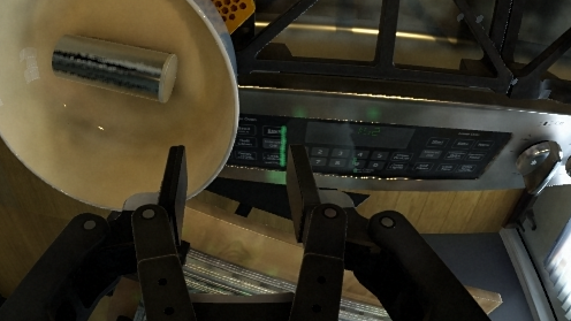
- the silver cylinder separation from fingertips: 4 inches
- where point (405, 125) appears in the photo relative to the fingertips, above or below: above
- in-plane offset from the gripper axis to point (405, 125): right 6 inches and down 2 inches
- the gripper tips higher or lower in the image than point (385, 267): higher
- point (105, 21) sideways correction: left 4 inches
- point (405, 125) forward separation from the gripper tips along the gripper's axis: 5 inches
